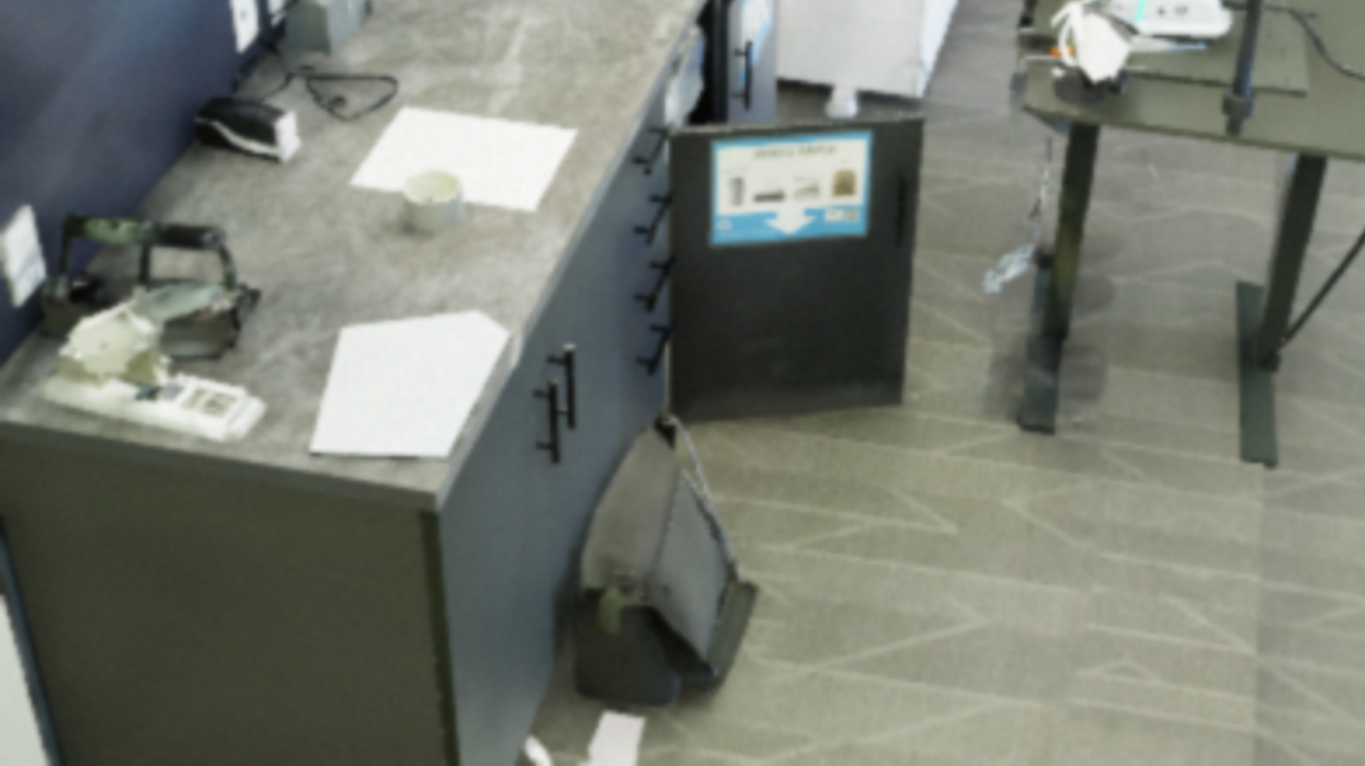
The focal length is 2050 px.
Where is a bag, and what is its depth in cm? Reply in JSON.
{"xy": [642, 621], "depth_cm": 330.8}
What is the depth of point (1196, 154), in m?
4.82
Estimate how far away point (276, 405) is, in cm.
263.9
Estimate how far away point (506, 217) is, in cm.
300.7
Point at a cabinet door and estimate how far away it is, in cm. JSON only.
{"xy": [757, 210], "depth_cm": 367.3}
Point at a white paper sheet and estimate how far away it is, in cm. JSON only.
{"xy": [409, 141], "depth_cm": 315.4}
